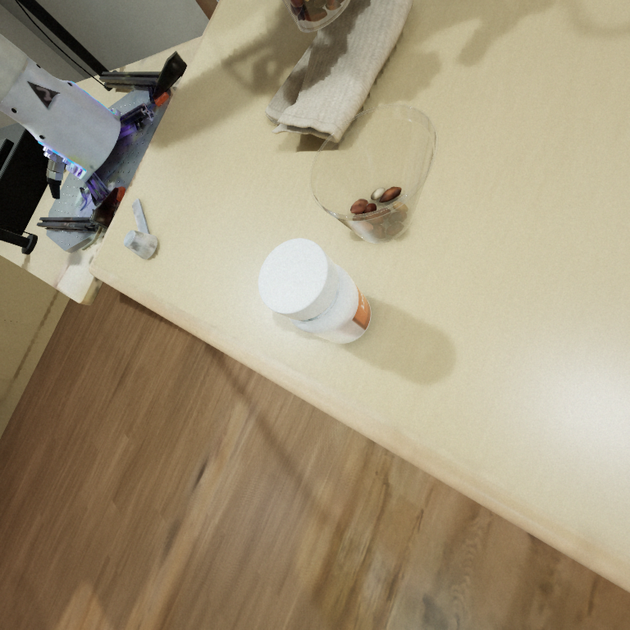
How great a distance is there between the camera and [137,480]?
4.343 feet

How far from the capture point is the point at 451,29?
0.242 m

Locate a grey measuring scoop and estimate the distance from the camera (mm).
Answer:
(140, 248), 356 mm

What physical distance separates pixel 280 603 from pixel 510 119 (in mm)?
1431

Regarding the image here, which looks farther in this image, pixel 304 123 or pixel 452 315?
pixel 304 123

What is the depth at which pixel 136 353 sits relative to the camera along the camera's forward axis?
1593mm

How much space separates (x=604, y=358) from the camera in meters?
0.142

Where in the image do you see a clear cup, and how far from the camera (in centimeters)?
[390,156], 19.8 centimeters

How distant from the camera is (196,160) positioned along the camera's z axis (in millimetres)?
384

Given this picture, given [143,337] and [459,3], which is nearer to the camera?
[459,3]

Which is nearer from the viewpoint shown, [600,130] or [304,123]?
[600,130]

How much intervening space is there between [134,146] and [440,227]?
70.9 centimetres

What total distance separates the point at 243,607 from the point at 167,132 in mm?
1556

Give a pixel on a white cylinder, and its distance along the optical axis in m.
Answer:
[300,285], 0.127 m

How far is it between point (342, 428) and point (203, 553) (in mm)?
862

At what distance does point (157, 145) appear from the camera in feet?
1.489

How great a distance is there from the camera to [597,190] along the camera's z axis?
0.533ft

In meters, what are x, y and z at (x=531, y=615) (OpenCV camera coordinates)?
(0.569, 0.788, 0.630)

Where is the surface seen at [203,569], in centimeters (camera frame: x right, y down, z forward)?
(-48.0, 110.1, 104.0)

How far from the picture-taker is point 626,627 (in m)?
0.567
